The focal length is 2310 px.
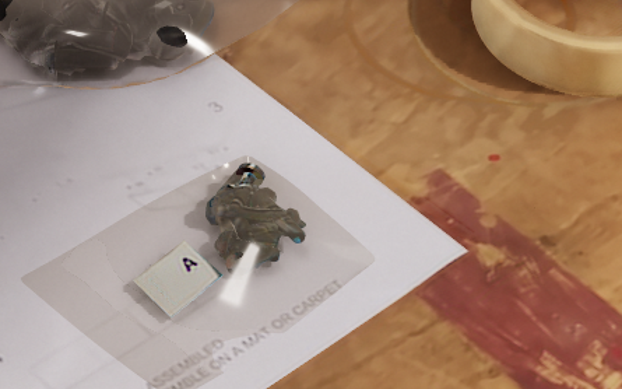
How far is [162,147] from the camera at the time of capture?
2.784 ft

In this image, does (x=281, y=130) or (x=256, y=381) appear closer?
(x=256, y=381)

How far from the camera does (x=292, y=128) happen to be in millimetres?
857

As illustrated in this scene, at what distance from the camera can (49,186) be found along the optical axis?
83.3cm

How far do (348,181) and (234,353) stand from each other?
0.298 feet

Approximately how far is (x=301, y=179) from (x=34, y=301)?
0.361 ft

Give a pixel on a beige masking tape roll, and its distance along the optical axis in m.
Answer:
[610, 59], 0.860 m

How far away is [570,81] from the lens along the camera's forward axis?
34.26 inches

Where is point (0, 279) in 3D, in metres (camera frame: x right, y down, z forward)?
(-0.108, 0.029, 0.802)

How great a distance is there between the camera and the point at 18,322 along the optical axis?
31.05 inches

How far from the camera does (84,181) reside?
83.6 centimetres

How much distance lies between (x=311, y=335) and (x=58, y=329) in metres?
0.086

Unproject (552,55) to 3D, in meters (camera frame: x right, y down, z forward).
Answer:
(0.090, -0.052, 0.864)

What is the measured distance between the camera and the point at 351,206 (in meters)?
0.831

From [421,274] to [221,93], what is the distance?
0.115m

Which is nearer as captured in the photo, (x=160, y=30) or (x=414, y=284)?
(x=414, y=284)

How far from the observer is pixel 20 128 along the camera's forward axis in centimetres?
85.4

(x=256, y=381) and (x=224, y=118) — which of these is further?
(x=224, y=118)
